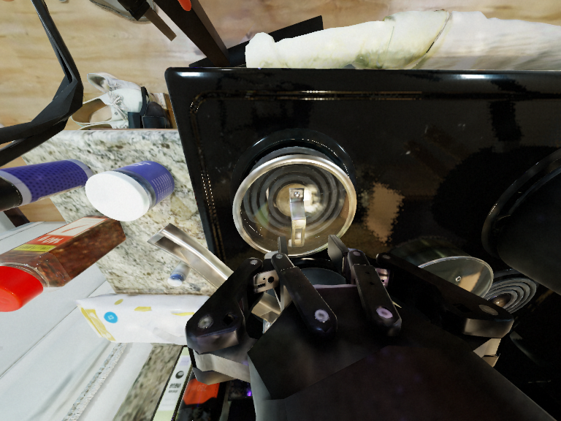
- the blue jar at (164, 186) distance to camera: 25.1 cm.
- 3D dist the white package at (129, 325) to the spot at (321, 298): 51.5 cm.
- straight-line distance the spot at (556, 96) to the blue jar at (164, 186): 52.7 cm.
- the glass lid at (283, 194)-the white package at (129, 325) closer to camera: The glass lid.
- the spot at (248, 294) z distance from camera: 11.4 cm.
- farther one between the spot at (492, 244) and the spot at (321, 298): The spot at (492, 244).
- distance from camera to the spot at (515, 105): 20.1 cm.
